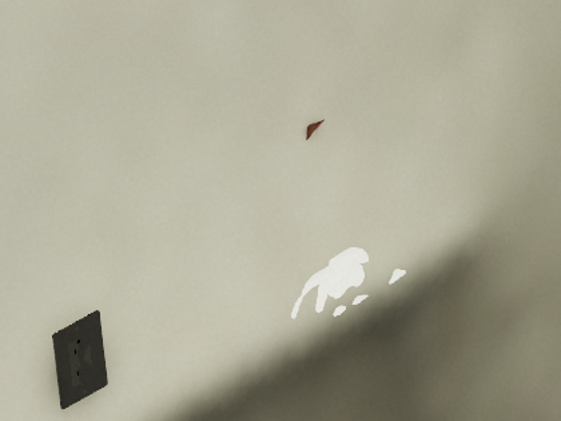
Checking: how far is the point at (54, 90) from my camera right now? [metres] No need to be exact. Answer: approx. 3.3m
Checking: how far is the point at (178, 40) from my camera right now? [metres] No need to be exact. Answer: approx. 3.4m
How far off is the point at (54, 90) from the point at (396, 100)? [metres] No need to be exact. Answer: approx. 0.6m
